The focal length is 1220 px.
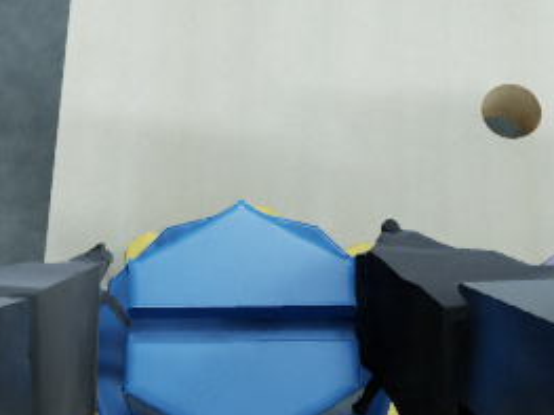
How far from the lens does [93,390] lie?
12.3 cm

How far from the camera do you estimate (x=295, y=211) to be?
6.84 inches

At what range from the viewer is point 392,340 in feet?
0.373

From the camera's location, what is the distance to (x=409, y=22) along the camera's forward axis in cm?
18.4

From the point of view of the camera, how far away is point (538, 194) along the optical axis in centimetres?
17.5

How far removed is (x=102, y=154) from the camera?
176 millimetres

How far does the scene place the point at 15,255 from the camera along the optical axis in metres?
0.305

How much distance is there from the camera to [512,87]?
18.2 cm

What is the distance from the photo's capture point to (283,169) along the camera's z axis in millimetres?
176
